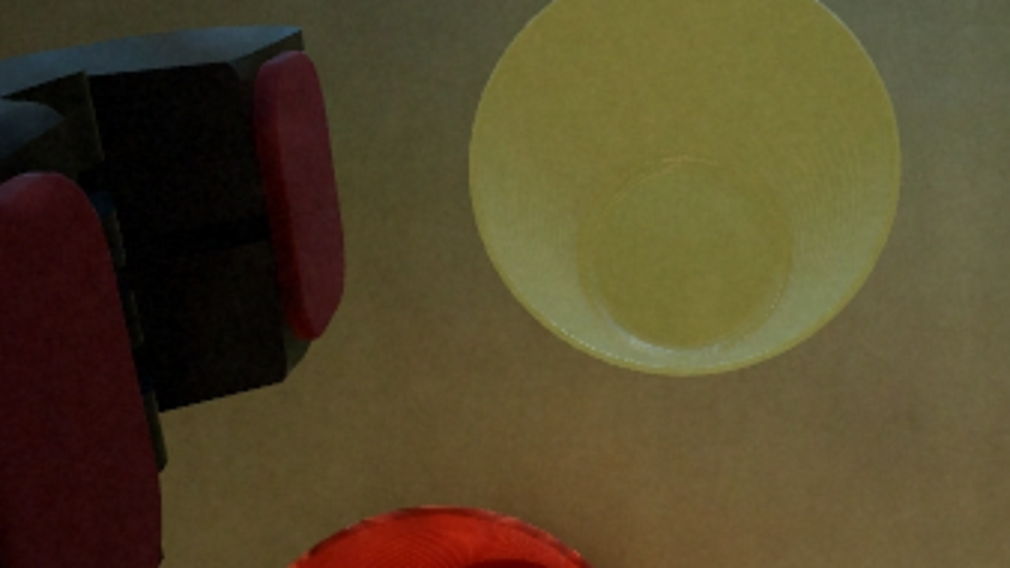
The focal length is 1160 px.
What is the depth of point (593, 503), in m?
0.279
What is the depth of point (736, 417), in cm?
28.1
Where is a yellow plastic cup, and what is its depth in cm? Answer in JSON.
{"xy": [679, 133], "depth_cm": 27.4}
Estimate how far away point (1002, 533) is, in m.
0.275
